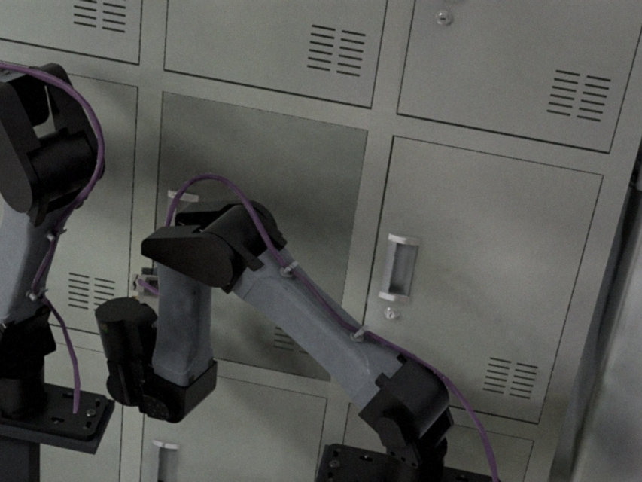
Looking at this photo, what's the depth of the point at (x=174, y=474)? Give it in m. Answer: 2.43
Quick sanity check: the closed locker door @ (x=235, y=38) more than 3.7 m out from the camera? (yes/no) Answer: No.
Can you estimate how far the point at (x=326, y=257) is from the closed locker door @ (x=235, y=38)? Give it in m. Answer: 0.34
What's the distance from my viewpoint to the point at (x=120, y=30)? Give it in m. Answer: 2.07
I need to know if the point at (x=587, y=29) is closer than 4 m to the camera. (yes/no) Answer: Yes.
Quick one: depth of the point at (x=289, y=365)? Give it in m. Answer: 2.26
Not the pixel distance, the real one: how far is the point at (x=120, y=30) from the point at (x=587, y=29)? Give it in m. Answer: 0.60
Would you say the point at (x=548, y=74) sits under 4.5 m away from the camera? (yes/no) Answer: Yes.
